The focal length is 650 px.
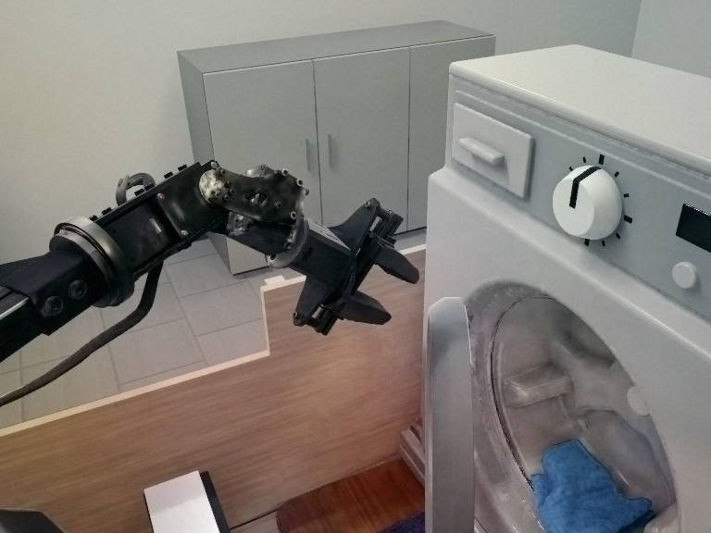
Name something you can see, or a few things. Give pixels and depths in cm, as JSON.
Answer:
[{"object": "blue cloth", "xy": [573, 473], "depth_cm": 60.0}, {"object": "washing machine dial", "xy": [594, 212], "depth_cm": 41.0}, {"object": "washing machine door", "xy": [449, 385], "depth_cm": 42.8}, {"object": "washing machine soap drawer", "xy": [500, 152], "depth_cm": 50.6}]

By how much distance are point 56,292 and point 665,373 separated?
341 millimetres

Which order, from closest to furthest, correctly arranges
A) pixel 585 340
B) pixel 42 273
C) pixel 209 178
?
pixel 42 273 < pixel 209 178 < pixel 585 340

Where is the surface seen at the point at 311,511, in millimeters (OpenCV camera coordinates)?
(-50, 278, 737)

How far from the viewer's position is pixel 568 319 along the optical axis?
0.651m

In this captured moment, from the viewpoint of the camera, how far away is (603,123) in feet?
1.349

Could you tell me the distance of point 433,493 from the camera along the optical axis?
1.359 feet

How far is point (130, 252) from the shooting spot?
32.3 cm

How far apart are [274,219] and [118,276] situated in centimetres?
10.2

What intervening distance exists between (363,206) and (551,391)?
32.5 cm

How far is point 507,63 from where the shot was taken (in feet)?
1.786

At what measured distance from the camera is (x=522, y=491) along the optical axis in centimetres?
63.4

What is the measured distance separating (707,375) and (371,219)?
21.6 cm

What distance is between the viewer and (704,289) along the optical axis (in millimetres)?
371

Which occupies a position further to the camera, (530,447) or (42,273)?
(530,447)

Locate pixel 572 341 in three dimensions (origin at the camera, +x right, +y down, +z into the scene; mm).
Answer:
(218, 76, 654)

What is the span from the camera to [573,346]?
649 millimetres

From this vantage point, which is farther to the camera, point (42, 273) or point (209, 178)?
point (209, 178)
